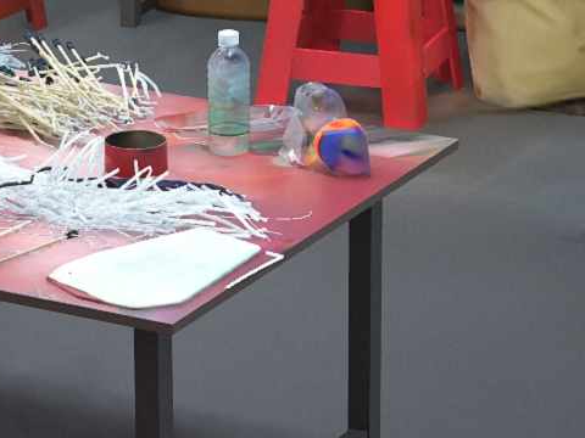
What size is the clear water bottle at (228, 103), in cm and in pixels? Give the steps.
Actual size ~ 17.9 cm
Endpoints: (228, 45), (228, 156)
Apparent size = 156 - 45 = 111 px
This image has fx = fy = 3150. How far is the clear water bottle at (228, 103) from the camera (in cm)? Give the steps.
Depth = focal length * actual size / apparent size = 3150 * 17.9 / 111 = 508.0 cm
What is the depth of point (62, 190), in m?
4.780
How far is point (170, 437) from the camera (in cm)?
456.2
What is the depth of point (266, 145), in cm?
503.7
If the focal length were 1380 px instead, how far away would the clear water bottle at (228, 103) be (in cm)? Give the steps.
Depth = focal length * actual size / apparent size = 1380 * 17.9 / 111 = 222.5 cm
